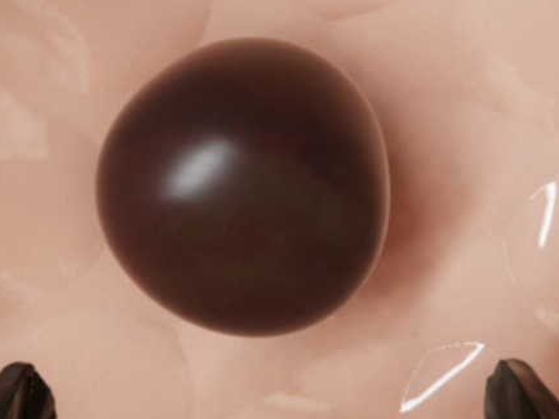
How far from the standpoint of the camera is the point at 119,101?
156 mm

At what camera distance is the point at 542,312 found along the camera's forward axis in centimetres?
16.2

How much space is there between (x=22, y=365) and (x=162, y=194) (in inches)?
1.42

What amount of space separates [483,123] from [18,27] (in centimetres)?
11.0

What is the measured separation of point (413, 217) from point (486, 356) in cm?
4.2

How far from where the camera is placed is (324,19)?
152 mm

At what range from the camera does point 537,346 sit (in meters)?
0.164

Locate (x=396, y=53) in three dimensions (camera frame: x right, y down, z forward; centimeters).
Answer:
(2.8, -3.8, 15.4)

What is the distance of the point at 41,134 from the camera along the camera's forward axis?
15.3 cm

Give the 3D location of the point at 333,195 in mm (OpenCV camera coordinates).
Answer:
(9, -2, 107)

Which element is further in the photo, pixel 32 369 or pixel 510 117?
pixel 510 117

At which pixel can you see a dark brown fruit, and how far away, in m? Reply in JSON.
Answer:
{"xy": [225, 152], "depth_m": 0.103}

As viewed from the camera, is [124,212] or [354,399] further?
[354,399]

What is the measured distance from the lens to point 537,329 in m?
0.164

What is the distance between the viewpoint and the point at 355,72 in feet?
0.516

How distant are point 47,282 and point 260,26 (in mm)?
84

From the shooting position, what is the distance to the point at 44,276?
6.38 inches

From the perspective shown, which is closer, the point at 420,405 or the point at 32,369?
the point at 32,369
